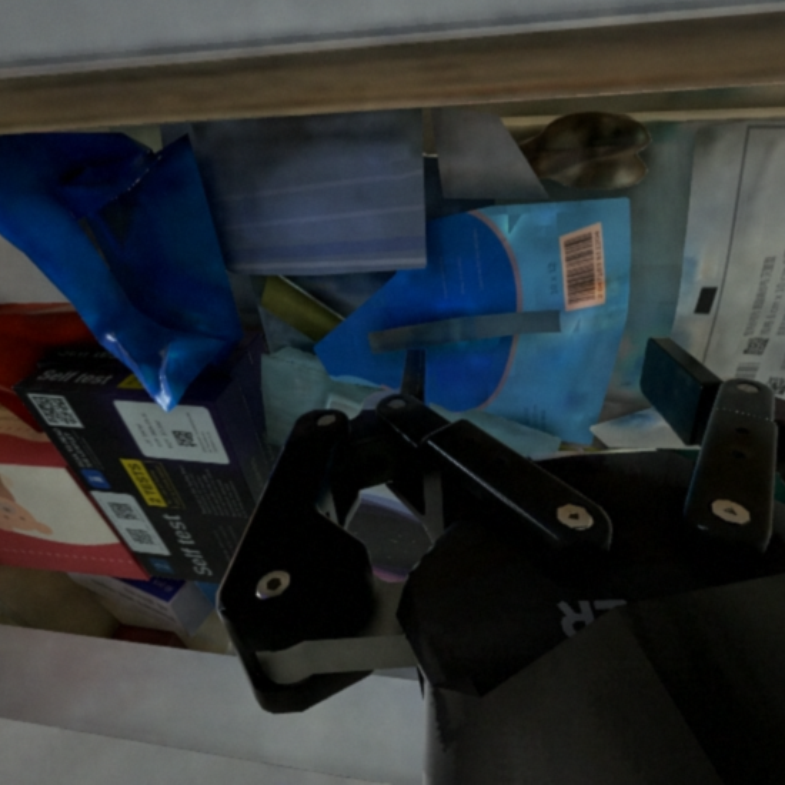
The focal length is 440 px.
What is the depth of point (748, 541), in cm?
6.8
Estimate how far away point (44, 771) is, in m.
0.239
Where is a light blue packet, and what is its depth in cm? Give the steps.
Location: (508, 324)
Edges: (450, 410), (502, 205)
Span in the image = √((502 - 450)² + (410 - 205)²) = 211 px
Actual span ≈ 8.9 cm
Depth = focal length · actual span / span in the image = 440 · 8.9 / 211 = 18.6 cm
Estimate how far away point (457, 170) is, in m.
0.161
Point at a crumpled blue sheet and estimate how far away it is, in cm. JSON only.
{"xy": [171, 310], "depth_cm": 21.7}
